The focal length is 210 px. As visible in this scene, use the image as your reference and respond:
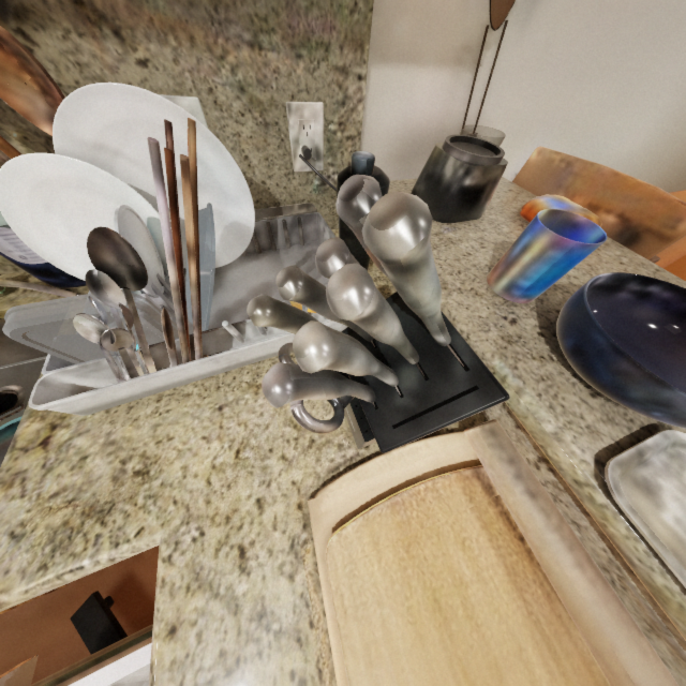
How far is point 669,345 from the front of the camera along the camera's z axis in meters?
0.29

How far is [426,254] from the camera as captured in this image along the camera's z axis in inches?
3.02

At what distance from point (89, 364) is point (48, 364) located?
51 mm

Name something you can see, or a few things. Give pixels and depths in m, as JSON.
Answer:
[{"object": "utensils", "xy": [121, 255], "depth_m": 0.195}]

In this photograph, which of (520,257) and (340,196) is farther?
(520,257)

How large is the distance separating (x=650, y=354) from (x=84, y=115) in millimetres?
843

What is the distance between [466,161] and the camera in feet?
1.33

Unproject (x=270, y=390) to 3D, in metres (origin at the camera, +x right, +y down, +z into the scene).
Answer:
(-0.035, 0.023, 0.099)

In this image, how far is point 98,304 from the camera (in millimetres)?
213

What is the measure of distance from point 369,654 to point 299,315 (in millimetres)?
322

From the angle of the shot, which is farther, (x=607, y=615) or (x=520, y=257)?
(x=520, y=257)

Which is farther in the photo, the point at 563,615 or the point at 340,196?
the point at 563,615

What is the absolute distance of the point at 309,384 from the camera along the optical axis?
115 mm

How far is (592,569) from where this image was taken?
200mm

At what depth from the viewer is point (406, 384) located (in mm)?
179

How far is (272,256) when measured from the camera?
0.52 m

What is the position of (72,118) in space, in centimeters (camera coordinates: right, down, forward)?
(-35.3, -29.3, 26.7)

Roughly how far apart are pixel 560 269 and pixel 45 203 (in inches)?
29.45
